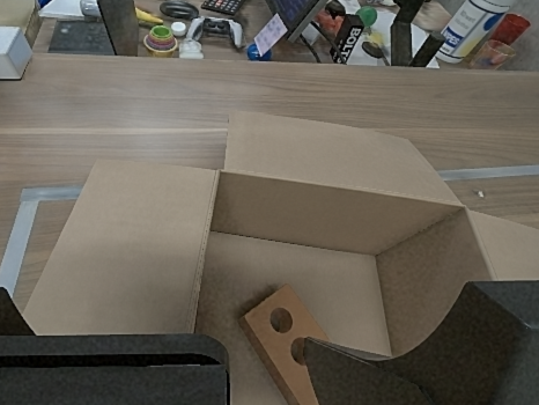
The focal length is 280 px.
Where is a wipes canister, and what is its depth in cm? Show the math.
Location: (481, 6)
Endpoints: (459, 8), (487, 32)
Size in the image = sqrt((487 - 459)^2 + (32 - 8)^2) = 37 px
Physical size ≈ 11.0 cm
Distance from the camera = focal length * physical size / size in the image = 280 * 11.0 / 37 = 83.2 cm
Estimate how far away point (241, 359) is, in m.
0.266
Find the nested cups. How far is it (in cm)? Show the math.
Location: (165, 48)
Endpoints: (143, 41), (176, 41)
Size in the image = 176 - 143 = 33 px
Physical size ≈ 8.4 cm
Distance from the camera = focal length * physical size / size in the image = 280 * 8.4 / 33 = 71.3 cm
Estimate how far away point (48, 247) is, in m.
0.308
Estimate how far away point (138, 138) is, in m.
0.401
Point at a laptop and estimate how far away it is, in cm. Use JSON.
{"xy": [112, 39], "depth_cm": 54.0}
